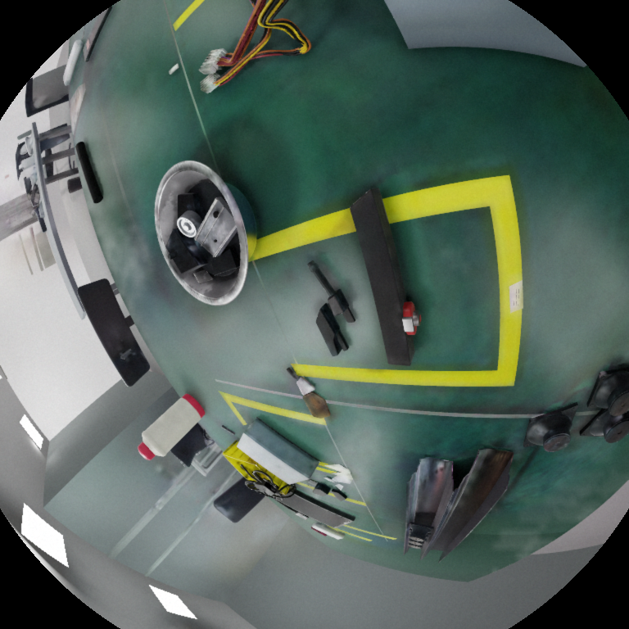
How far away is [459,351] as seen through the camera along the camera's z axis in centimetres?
21.2

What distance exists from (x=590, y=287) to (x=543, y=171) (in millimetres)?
101

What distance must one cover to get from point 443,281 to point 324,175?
0.13 meters

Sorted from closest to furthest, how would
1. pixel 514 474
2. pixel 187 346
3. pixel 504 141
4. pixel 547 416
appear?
pixel 504 141 → pixel 547 416 → pixel 514 474 → pixel 187 346

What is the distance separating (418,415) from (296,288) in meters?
0.21

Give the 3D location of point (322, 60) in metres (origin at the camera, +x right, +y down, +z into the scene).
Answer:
(0.006, -0.208, 0.134)

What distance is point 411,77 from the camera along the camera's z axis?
11.7 cm

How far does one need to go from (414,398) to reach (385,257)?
6.91 inches

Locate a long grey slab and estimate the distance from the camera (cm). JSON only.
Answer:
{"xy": [311, 506], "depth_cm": 69.9}

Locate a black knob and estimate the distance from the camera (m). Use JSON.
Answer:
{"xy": [554, 431], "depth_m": 0.162}

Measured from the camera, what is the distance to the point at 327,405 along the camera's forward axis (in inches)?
13.86

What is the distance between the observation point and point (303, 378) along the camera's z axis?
1.121 ft

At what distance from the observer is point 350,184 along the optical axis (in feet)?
0.62

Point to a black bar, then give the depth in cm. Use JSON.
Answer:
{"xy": [378, 242], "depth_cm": 17.9}

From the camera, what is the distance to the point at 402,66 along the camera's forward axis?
0.12m

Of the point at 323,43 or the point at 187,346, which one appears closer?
the point at 323,43

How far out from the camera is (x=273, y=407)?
17.39 inches

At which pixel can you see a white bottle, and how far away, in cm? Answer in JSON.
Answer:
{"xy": [160, 443], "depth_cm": 55.5}

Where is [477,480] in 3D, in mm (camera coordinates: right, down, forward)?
(257, 261, 282)

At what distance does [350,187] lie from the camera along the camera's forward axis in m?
0.19

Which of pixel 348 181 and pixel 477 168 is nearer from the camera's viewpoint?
pixel 477 168
